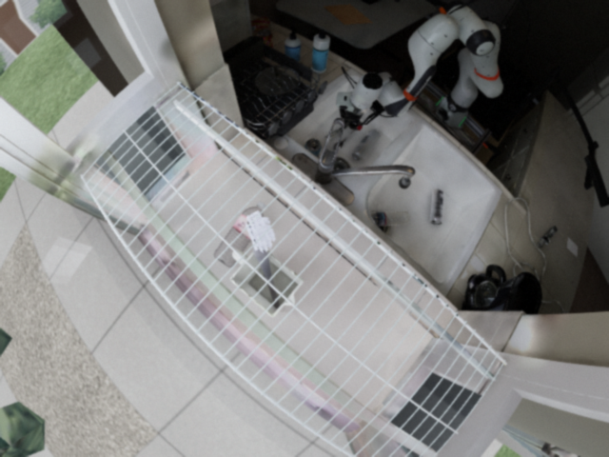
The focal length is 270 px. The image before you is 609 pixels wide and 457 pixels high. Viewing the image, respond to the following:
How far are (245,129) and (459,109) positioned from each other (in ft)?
3.12

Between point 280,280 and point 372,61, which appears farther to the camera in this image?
point 372,61

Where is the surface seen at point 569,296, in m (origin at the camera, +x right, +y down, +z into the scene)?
(1.238, 0.318, 0.790)

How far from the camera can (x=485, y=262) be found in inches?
32.18

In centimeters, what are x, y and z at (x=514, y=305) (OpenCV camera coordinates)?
(55.8, 20.4, 54.2)

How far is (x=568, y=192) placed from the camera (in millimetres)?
926

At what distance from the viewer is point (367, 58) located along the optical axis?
2224 mm

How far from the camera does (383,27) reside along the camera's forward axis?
139.1 centimetres

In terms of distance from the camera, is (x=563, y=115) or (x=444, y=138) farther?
(x=563, y=115)

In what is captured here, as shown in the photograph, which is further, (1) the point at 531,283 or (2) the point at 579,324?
(1) the point at 531,283

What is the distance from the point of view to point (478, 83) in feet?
2.69

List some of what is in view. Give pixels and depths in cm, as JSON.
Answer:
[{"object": "can", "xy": [439, 195], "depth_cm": 107.8}]

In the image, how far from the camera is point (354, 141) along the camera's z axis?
1.13 m

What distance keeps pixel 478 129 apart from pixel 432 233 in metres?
0.66

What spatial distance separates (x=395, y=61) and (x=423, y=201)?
1.95 metres

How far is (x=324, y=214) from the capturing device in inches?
29.22

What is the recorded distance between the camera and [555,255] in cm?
83.6

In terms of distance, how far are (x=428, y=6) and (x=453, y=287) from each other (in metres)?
2.27
